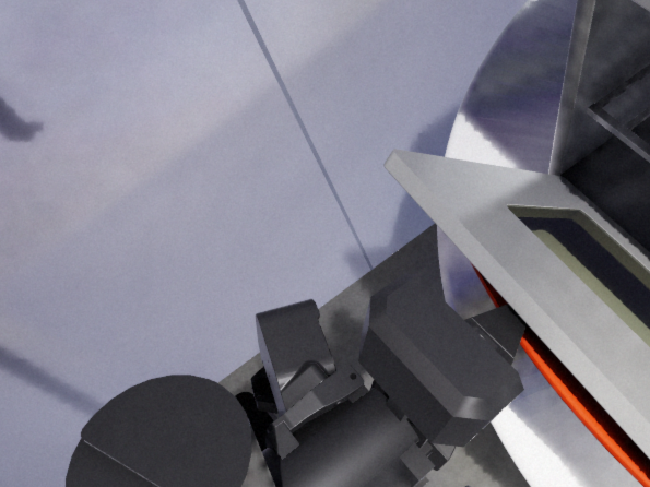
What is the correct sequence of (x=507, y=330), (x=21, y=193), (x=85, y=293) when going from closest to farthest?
(x=507, y=330) < (x=21, y=193) < (x=85, y=293)

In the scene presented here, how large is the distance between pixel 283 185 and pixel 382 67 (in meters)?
0.32

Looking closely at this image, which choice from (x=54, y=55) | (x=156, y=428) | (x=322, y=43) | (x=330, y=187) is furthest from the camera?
(x=330, y=187)

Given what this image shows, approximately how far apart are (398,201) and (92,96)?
89.5 centimetres

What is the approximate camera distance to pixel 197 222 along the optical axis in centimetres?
112.8

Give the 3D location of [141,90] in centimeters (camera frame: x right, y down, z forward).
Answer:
(-28.3, -23.4, 85.2)

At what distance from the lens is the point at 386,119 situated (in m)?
1.23

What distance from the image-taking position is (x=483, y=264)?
28.3 centimetres

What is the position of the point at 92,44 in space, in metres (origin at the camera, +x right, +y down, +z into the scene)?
(-0.320, -0.271, 0.764)

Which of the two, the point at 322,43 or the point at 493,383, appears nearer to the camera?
the point at 493,383

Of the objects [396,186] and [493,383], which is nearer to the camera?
[493,383]

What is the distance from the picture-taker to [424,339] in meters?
0.19

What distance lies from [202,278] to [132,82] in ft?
1.80

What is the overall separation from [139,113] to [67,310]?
1.553ft

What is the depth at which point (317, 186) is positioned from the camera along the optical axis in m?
1.27

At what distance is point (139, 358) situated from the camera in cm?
136.8

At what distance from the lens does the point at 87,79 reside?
79.4cm

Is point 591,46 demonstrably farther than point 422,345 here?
Yes

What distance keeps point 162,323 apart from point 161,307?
2.71 inches

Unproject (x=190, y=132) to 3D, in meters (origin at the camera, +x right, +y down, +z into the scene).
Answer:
(-0.235, -0.191, 0.960)

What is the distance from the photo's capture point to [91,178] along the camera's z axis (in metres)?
0.91

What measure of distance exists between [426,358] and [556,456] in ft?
1.10

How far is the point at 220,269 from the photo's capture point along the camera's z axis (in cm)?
128.7
